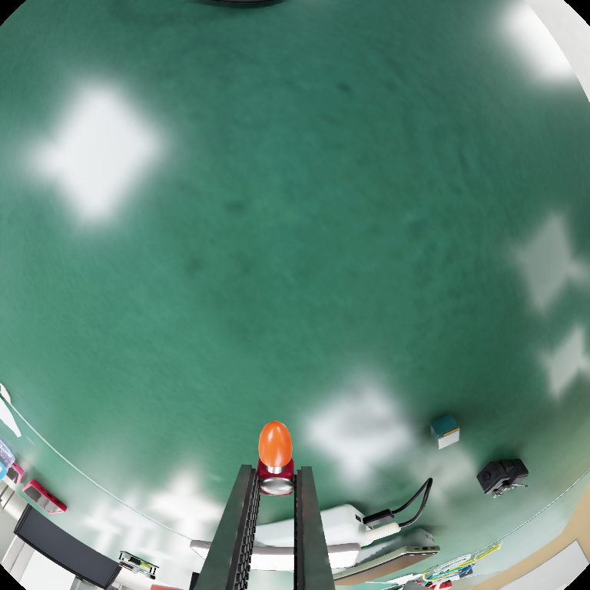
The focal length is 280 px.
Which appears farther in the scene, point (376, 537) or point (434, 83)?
point (376, 537)

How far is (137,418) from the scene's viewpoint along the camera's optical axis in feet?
0.54

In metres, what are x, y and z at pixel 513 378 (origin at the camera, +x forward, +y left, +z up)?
(0.156, -0.165, -0.063)

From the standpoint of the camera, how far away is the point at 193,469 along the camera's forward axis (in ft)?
0.60

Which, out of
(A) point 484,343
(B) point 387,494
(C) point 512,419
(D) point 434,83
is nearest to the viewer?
(D) point 434,83

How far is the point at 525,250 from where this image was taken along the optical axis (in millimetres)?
124

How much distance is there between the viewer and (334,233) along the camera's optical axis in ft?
0.40

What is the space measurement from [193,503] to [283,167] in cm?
29.6

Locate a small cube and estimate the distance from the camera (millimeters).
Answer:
[445, 436], 149 millimeters

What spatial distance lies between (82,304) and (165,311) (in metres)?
0.06

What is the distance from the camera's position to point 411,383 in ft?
0.50

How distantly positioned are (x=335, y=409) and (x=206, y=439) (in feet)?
0.31

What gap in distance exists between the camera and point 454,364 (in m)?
0.15

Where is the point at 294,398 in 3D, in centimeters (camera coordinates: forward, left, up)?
(15.4, 0.0, -6.1)

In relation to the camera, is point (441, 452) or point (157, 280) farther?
point (441, 452)

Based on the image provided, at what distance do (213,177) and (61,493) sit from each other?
0.53 meters

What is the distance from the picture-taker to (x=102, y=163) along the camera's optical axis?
0.11 m

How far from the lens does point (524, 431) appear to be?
0.18m

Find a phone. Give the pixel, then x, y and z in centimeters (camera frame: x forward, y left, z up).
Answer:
[408, 552], at (19.2, -12.7, -28.9)

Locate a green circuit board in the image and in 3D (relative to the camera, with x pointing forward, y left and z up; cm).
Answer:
(138, 560), at (33.2, 34.8, -59.0)
